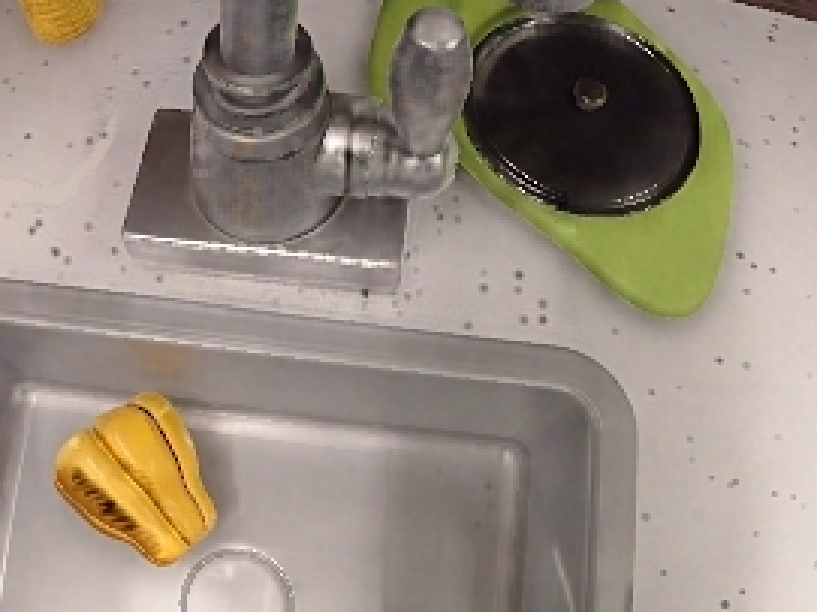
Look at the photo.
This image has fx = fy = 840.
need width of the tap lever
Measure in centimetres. 2
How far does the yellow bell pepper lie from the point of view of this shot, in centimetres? 26
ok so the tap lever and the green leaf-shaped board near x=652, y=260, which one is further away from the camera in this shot green leaf-shaped board
